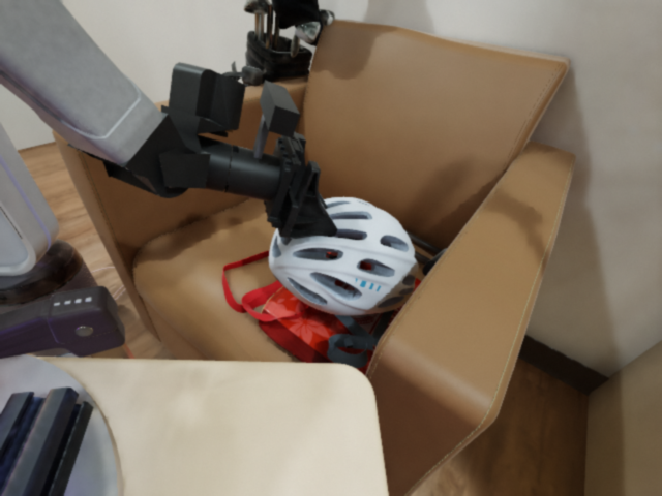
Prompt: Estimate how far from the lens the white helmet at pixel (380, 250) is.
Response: Around 42.7 centimeters.

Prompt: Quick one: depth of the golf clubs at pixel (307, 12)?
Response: About 72.3 centimeters.

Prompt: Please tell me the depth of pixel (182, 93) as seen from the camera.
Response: About 29.7 centimeters.

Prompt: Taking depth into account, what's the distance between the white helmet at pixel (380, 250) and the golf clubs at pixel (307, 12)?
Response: The distance is about 64.0 centimeters.

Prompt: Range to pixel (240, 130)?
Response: Depth: 73.2 centimeters.

